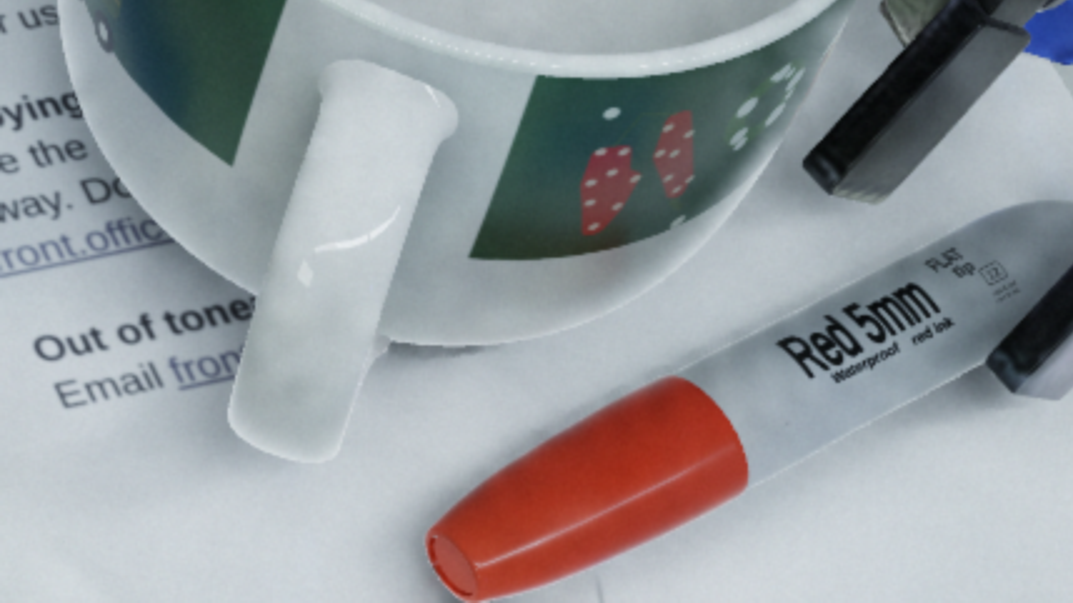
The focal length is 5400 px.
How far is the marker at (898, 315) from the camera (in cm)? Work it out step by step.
True size: about 2.1 cm
Edges: (875, 270), (935, 388)
Apparent size = sqrt((935 - 875)^2 + (388 - 270)^2) = 132 px
Distance = focal length * true size / apparent size = 5400 * 2.1 / 132 = 85.9 cm
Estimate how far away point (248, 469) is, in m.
0.804
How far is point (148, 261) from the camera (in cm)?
82.3
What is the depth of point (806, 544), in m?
0.825
